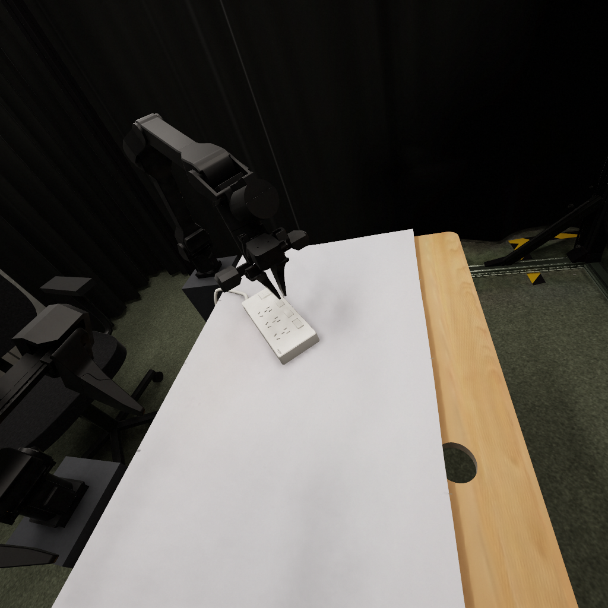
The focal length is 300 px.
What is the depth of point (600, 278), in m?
1.23
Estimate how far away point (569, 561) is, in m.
0.73
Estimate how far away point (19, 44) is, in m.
1.43
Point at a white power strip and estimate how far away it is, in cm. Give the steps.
Pixel: (281, 321)
Edges: (261, 334), (296, 311)
Apparent size = sqrt((296 - 261)**2 + (334 - 311)**2) = 42 px
Physical size ~ 8.8 cm
Depth = focal length * physical size / apparent size = 300 * 8.8 / 42 = 62.9 cm
